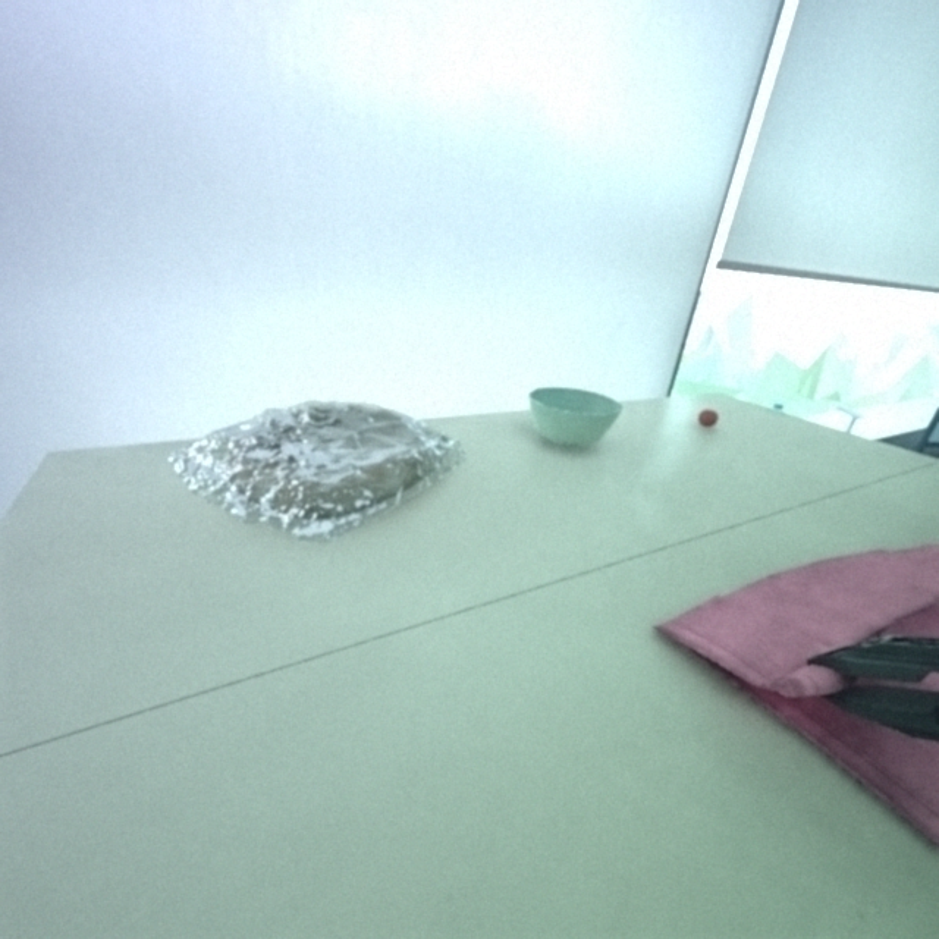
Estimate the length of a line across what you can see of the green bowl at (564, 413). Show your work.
Physical size ~ 11.5 cm
Opposite edges: (532, 416), (617, 416)
Size in the image = 617 - 532 = 85 px
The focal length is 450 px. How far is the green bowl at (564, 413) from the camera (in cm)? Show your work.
Distance from the camera = focal length * physical size / size in the image = 450 * 11.5 / 85 = 60.9 cm
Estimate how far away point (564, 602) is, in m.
0.347
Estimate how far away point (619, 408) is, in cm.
63.8
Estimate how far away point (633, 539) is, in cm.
43.8
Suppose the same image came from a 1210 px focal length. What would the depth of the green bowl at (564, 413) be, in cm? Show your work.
Distance from the camera = focal length * physical size / size in the image = 1210 * 11.5 / 85 = 163.7 cm
